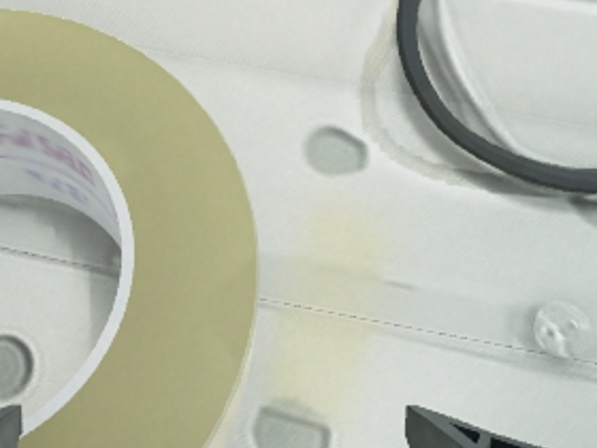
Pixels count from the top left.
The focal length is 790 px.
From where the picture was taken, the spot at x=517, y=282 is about 22 centimetres away.
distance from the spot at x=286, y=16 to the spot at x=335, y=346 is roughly 10 centimetres
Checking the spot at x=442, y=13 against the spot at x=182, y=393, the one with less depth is the spot at x=182, y=393.
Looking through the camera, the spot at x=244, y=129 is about 23 centimetres away.
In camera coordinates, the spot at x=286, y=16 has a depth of 24 centimetres.
